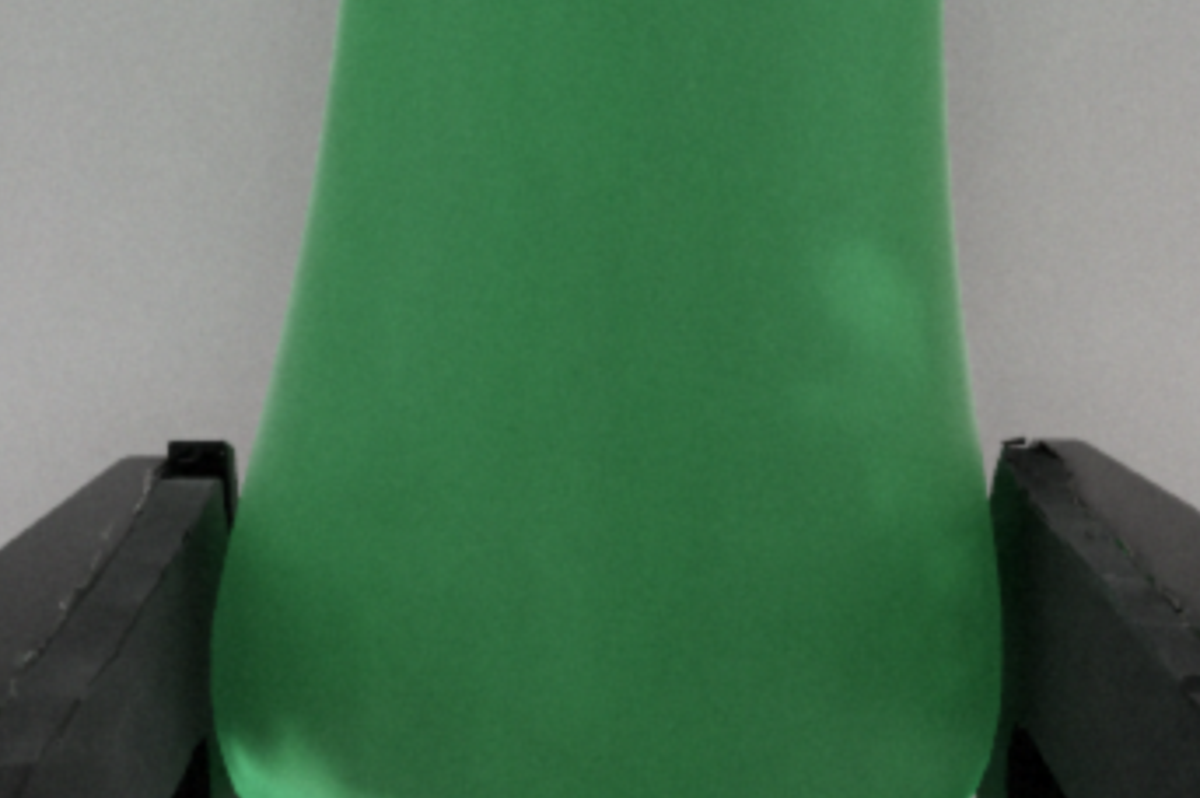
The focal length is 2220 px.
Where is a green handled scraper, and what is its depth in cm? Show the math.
Location: (718, 344)
Opposite edges: (290, 288), (961, 288)
Size in pixels = 961 − 290 = 671 px
Actual size ≈ 2.6 cm
Depth = focal length × actual size / size in pixels = 2220 × 2.6 / 671 = 8.6 cm
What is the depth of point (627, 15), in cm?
7.9
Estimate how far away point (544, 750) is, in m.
0.084
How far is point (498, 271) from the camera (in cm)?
8.2
